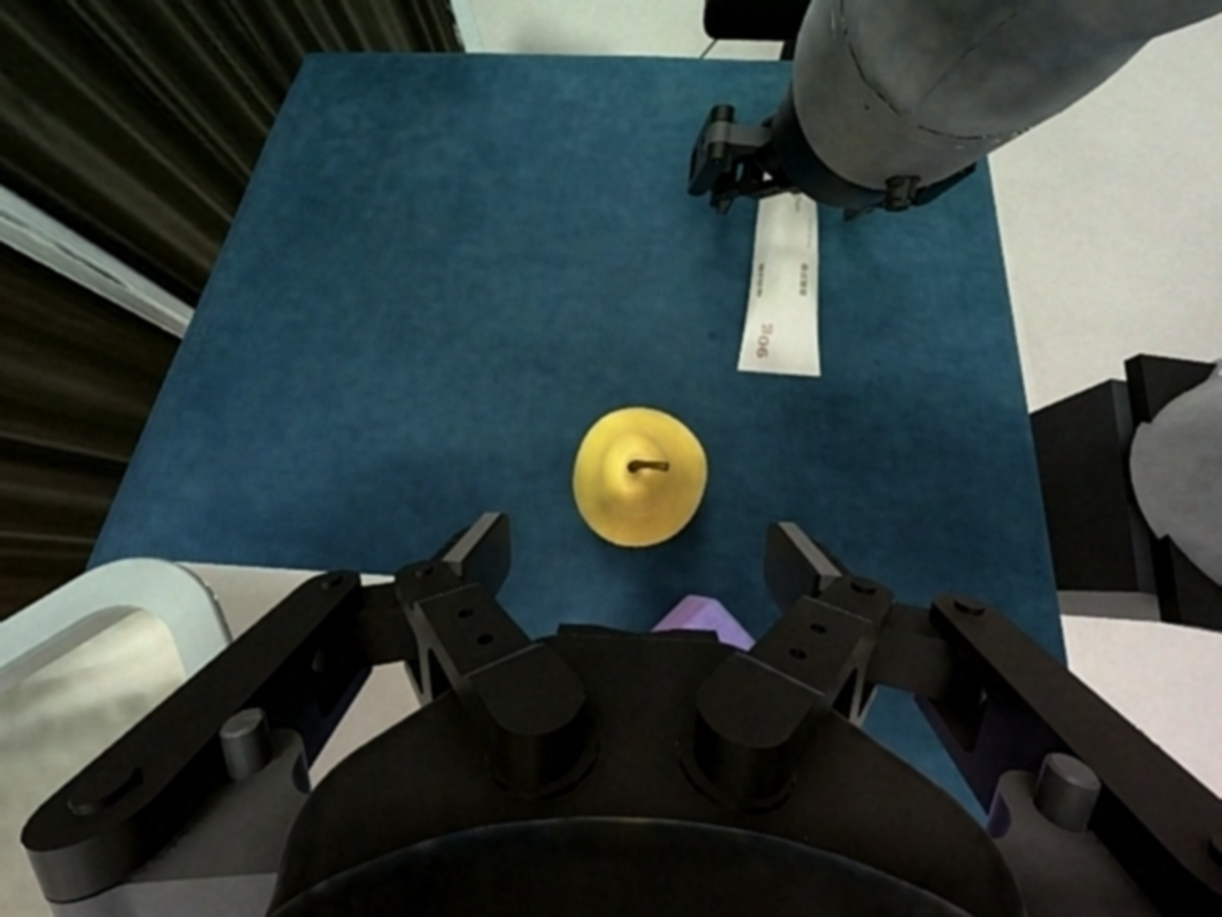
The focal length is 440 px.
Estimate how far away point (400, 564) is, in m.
0.277
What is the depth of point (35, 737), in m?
0.160
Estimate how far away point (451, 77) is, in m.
0.395
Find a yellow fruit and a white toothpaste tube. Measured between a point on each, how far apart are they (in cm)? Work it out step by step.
Yellow fruit: at (659, 494), depth ≈ 19.2 cm
White toothpaste tube: at (774, 298), depth ≈ 30.5 cm
Offset across the image ≈ 15.7 cm
Depth offset = 30.5 - 19.2 = 11.3 cm
Distance = √(offset across the image² + depth offset²) = √(15.7² + 11.3²) = 19.3 cm
